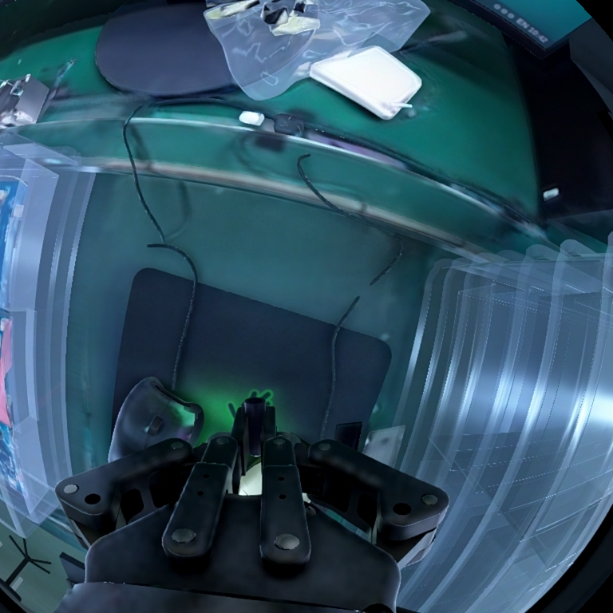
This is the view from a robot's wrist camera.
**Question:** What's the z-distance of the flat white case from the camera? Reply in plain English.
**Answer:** The camera is separated from the flat white case by 16.9 centimeters.

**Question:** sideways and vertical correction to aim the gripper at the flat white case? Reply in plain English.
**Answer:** To point right at the flat white case, I need to shift 8.0 centimeters right and 23.9 centimeters up.

